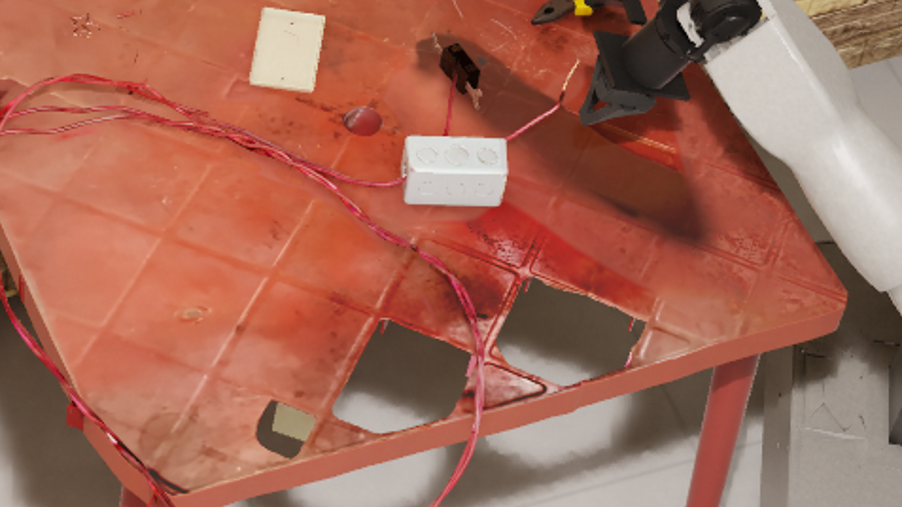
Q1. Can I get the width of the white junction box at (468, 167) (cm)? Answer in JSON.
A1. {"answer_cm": 7}

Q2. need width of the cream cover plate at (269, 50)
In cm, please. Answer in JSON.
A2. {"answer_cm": 7}

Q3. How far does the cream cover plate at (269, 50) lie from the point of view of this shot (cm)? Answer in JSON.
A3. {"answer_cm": 289}

